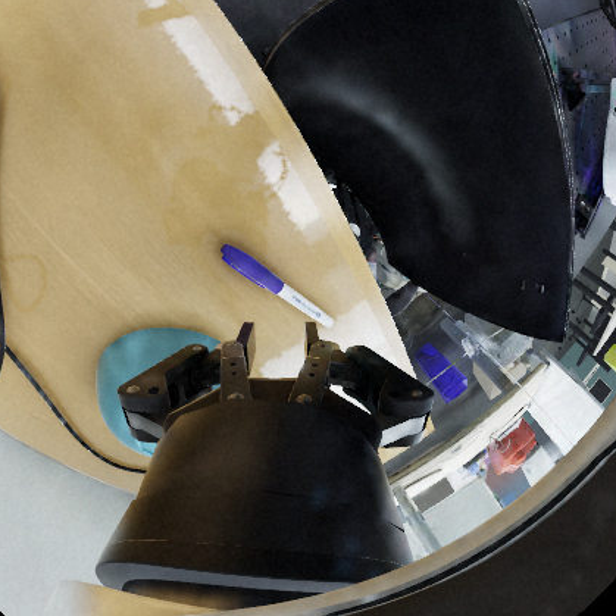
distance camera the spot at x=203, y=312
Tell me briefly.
Somewhere near 25.5 cm.
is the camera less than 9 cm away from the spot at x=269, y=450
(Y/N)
Y.
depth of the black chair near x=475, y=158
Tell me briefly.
Its depth is about 21.3 cm.
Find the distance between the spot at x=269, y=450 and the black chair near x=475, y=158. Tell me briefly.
Approximately 27.2 cm.
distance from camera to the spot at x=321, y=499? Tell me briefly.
Roughly 4.8 cm from the viewpoint.
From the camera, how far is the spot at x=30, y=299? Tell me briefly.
Close to 18.3 cm.
